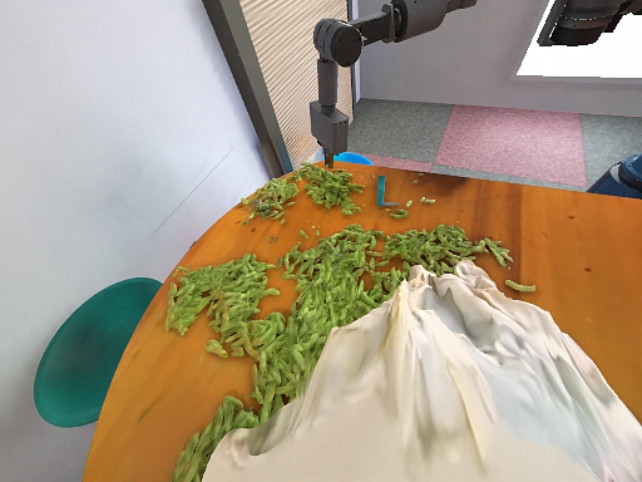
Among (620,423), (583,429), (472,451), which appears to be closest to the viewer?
(472,451)

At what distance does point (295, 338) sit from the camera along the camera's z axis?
44.5cm

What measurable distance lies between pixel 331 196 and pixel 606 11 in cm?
64.3

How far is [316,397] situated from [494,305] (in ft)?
1.073

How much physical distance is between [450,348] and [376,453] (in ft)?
0.523

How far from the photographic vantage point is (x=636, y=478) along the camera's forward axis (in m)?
0.312

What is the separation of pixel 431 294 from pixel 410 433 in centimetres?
24.2

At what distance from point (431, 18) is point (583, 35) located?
0.310 metres

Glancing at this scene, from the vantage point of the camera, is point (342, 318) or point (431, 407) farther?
point (342, 318)

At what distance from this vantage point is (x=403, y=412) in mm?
285

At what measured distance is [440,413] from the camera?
285mm

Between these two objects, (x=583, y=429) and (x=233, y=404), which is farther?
(x=233, y=404)

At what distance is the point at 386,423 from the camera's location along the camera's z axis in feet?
0.933

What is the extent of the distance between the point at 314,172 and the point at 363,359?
0.594 metres

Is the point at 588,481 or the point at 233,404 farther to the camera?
the point at 233,404

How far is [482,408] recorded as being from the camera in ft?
0.945

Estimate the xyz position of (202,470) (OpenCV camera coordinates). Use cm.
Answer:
(-19.7, 38.1, 39.9)

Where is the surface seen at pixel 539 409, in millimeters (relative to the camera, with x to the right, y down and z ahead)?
(273, 211, 299)

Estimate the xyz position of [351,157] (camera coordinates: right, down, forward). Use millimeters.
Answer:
(232, -630, 1810)

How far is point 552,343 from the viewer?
14.25 inches

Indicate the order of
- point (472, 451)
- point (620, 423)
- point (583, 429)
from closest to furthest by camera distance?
point (472, 451)
point (583, 429)
point (620, 423)

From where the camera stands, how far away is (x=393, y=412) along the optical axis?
288 millimetres

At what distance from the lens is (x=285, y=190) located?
2.490ft
